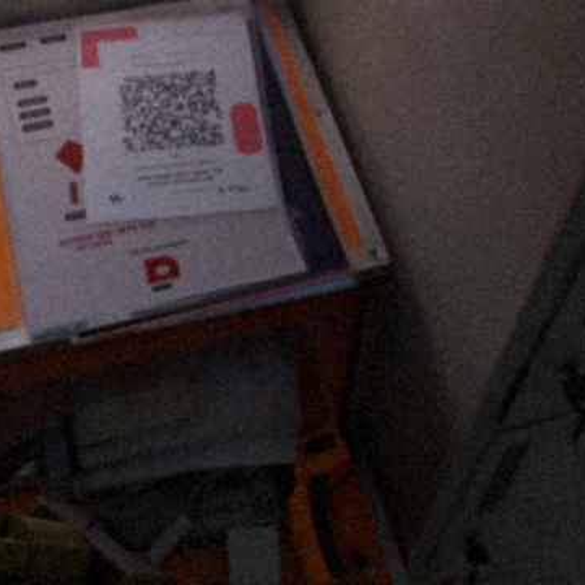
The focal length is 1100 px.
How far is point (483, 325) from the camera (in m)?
0.740
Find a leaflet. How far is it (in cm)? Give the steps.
Pixel: (60, 296)
Opposite edges: (0, 186), (275, 136)
Size in the image = √((275 - 0)² + (186 - 136)²) = 280 px
Actual size ≈ 22.2 cm
Distance from the camera = focal length × actual size / size in the image = 1100 × 22.2 / 280 = 87.2 cm
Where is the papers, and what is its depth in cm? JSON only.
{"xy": [342, 283], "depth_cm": 83.8}
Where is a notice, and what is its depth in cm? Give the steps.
Pixel: (161, 125)
Opposite edges: (81, 124), (261, 109)
Size in the image = √((261 - 81)² + (124 - 109)²) = 181 px
Actual size ≈ 14.7 cm
Distance from the camera = focal length × actual size / size in the image = 1100 × 14.7 / 181 = 89.3 cm
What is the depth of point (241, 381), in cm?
101.3
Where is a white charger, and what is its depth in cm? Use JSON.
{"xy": [255, 554], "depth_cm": 100.6}
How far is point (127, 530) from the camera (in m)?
0.841
